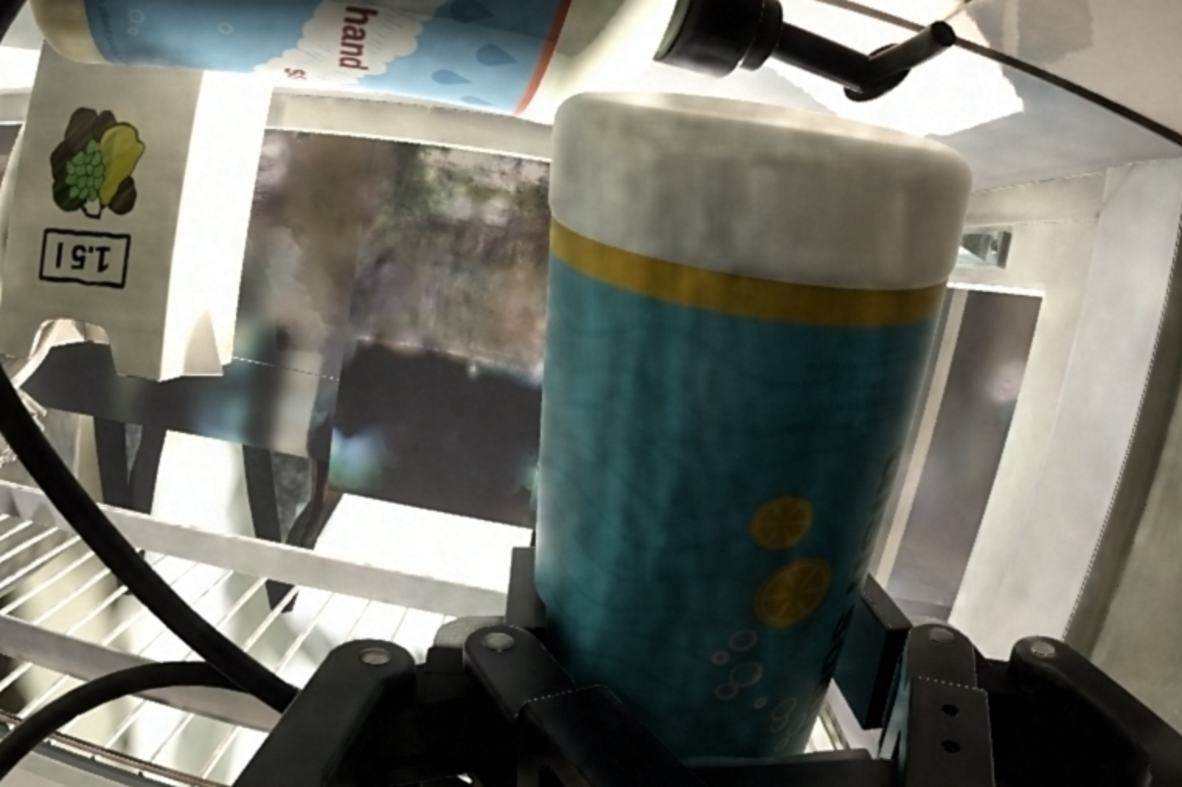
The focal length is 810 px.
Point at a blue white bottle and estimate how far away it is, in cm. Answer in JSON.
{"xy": [796, 242], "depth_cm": 8.6}
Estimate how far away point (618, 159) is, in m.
0.090
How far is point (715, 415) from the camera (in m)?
0.100
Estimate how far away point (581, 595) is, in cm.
12.7
